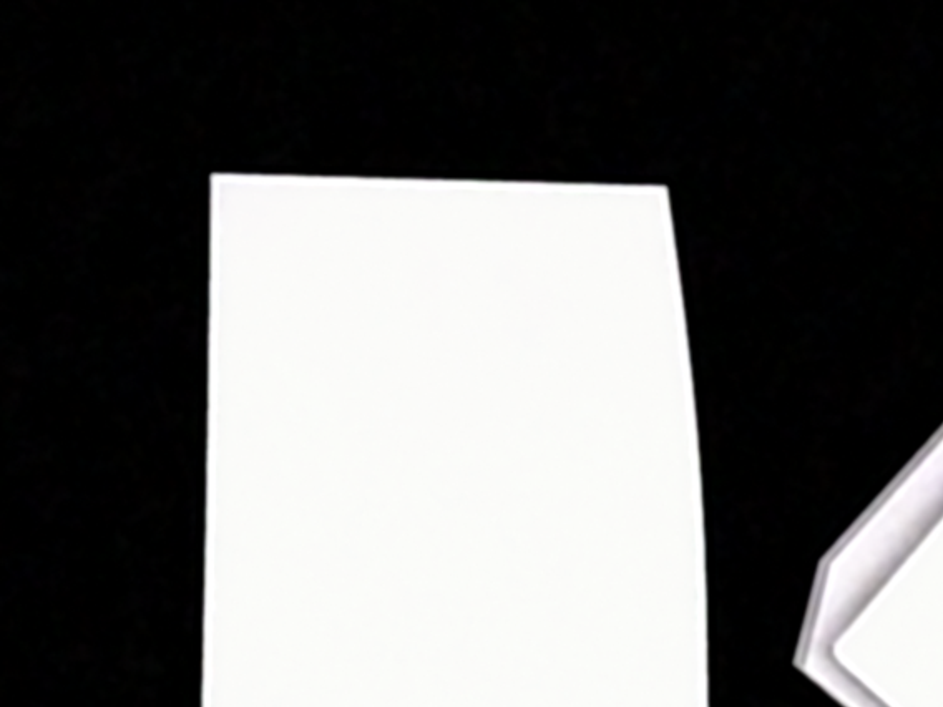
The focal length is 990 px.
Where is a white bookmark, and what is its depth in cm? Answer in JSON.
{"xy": [390, 495], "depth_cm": 13.6}
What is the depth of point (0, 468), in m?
0.139
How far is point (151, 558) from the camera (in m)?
0.138
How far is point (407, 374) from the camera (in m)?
0.138
